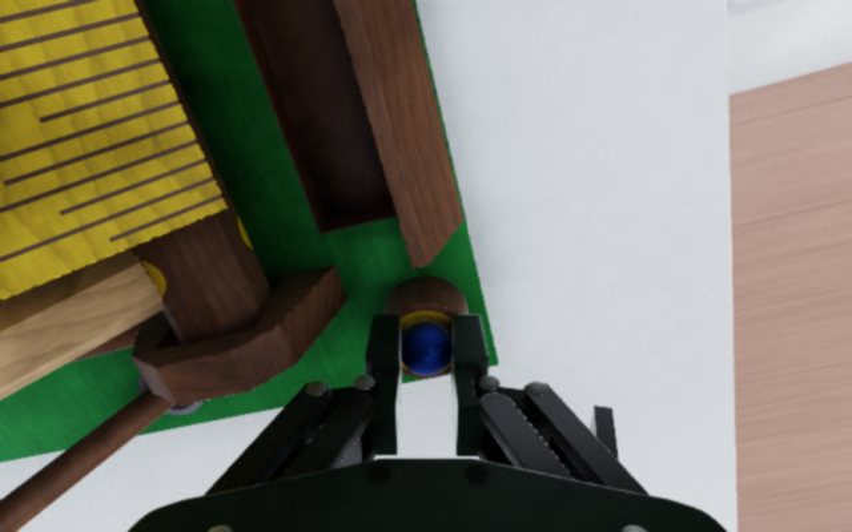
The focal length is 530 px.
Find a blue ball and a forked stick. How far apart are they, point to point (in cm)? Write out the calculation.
Blue ball: pixel (434, 339), depth: about 13.2 cm
Forked stick: pixel (145, 410), depth: about 15.7 cm
Offset across the image: about 8.8 cm
Depth offset = 15.7 - 13.2 = 2.5 cm
Straight-line distance = sqrt(offset across the image^2 + depth offset^2) = sqrt(8.8^2 + 2.5^2) = 9.1 cm
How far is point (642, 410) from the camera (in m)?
0.190
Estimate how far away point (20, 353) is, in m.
0.106
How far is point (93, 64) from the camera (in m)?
0.096
